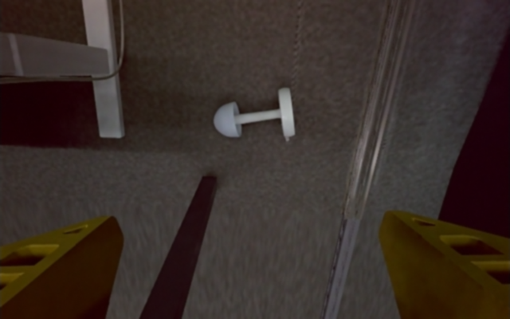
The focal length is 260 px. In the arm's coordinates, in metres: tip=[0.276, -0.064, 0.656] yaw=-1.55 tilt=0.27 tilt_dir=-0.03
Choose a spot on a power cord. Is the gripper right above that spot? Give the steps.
Power cord: at (31, 78)
Where the gripper would land: (249, 93)
Gap right in the picture ~ -0.295 m
Gap up in the picture ~ 0.048 m
Picture right, in the arm's axes = (cos(yaw), sin(yaw)) = (cos(-1.55), sin(-1.55)) = (0.021, -1.000)
Picture up, in the arm's axes = (-sin(yaw), cos(yaw)) = (1.000, 0.021)
Move = gap right * picture right + gap up * picture up = -0.295 * (0.021, -1.000) + 0.048 * (1.000, 0.021) = (0.042, 0.296) m
New position = tip + move = (0.276, -0.064) + (0.042, 0.296) = (0.318, 0.232) m
Length of the move = sqrt(0.042**2 + 0.296**2) = 0.299 m
Lined up (within 0.02 m)? 0.299 >= 0.02, so no
